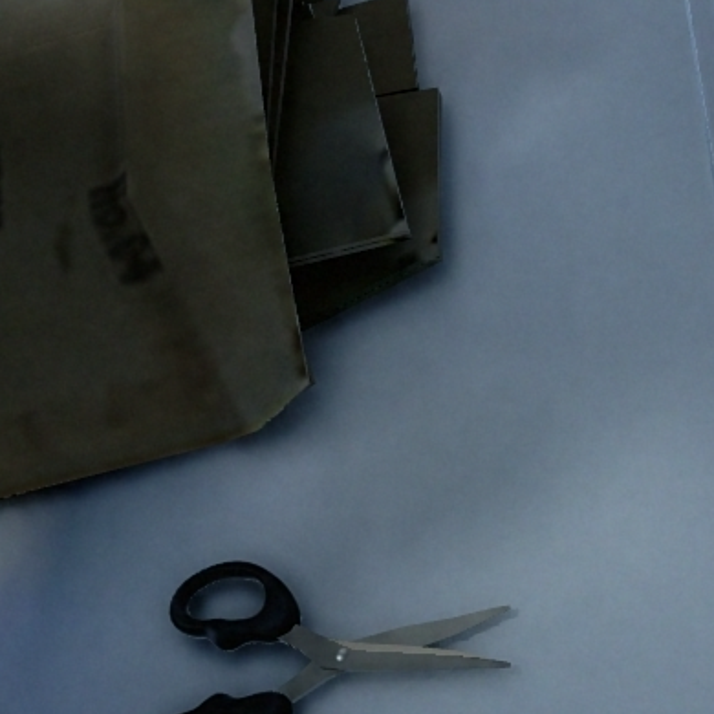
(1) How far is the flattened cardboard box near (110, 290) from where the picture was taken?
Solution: 56.0 centimeters
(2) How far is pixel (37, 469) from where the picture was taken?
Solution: 57.2 centimeters
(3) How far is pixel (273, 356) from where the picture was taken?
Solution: 53.4 centimeters
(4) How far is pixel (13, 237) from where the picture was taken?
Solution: 57.0 centimeters
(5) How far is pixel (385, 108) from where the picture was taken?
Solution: 61.9 centimeters
